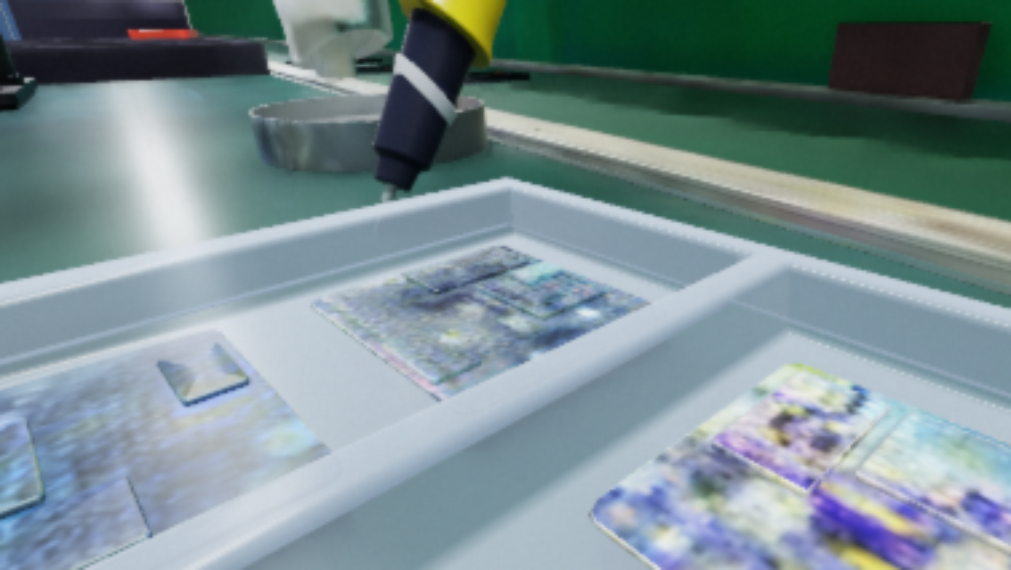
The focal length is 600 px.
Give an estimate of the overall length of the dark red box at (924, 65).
5.2 inches

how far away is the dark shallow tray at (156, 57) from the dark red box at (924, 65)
36.8 inches

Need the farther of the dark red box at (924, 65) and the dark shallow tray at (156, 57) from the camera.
The dark shallow tray

